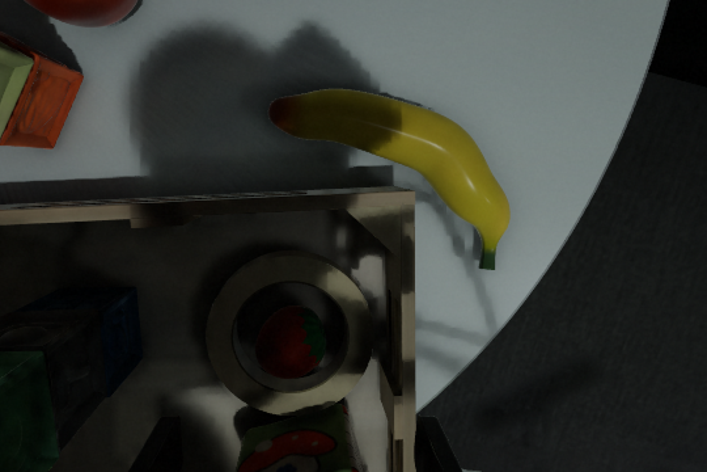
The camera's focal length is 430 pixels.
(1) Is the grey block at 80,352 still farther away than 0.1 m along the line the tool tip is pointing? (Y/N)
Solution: N
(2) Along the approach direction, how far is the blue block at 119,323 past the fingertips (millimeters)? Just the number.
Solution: 109
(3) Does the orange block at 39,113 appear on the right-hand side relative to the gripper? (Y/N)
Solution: N
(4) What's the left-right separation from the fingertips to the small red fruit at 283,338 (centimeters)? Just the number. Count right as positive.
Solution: -1.2
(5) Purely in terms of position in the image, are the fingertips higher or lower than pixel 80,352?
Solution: lower
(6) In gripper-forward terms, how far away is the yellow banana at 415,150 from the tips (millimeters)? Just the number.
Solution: 108
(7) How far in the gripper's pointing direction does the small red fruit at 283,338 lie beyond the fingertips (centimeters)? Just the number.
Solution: 9.5
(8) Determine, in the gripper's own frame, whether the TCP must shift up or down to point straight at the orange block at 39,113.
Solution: up
